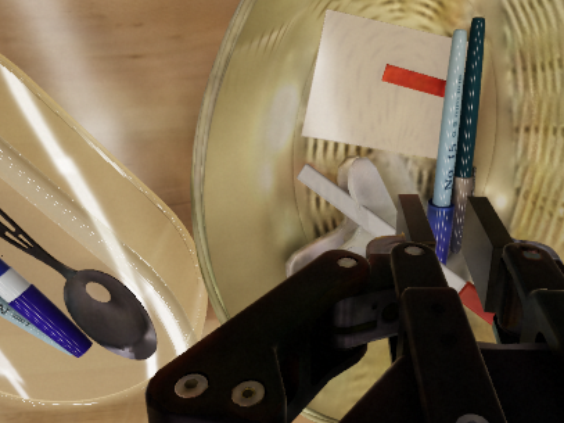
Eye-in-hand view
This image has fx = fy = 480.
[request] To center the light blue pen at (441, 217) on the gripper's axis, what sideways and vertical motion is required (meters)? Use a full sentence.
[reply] In the gripper's frame, pointing the fingers straight at the light blue pen at (441, 217) calls for a shift of 0.012 meters right and 0.028 meters down.
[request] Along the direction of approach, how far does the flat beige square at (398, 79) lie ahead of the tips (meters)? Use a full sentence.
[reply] The gripper's remaining advance to be level with the flat beige square at (398, 79) is 0.068 meters.
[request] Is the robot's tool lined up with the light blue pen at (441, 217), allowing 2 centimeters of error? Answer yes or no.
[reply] no
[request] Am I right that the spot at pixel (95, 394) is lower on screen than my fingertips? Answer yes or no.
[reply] Yes.
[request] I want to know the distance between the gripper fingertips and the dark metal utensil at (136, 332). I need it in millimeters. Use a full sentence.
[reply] The separation between the fingertips and the dark metal utensil at (136, 332) measures 181 millimeters.
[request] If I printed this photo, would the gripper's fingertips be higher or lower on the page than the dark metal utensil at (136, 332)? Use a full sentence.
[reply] In the photo, the gripper's fingertips appear higher than the dark metal utensil at (136, 332).
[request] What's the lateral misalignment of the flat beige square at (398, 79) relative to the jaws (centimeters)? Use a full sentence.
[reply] To line the gripper up with the flat beige square at (398, 79), it needs to move 1.0 centimeters left.
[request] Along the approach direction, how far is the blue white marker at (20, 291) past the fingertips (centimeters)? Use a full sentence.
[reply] Only counting the approach direction, the blue white marker at (20, 291) is forward of the fingertip plane by 4.5 centimeters.
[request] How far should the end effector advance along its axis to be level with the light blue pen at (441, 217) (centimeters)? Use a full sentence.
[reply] Along where the gripper points, the separation between its tips and the light blue pen at (441, 217) is 6.2 centimeters.
